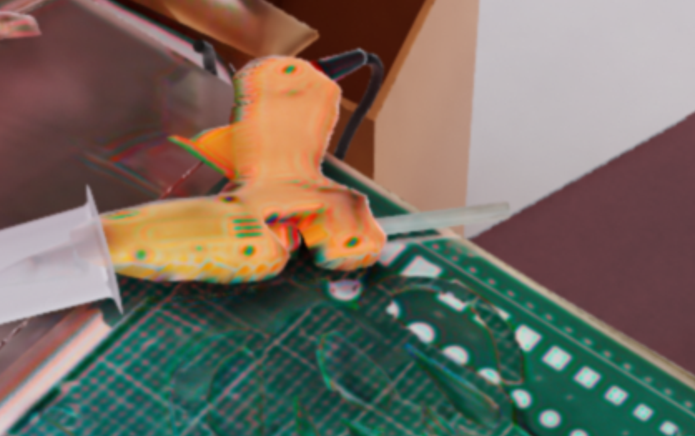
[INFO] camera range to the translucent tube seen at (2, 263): 0.98 m
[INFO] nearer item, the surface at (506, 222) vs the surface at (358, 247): the surface at (358, 247)
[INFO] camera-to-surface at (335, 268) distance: 1.01 m
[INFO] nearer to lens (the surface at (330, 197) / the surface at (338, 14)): the surface at (330, 197)
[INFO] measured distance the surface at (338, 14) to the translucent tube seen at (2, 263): 0.90 m
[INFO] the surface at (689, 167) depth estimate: 1.63 m
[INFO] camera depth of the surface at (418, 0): 1.78 m
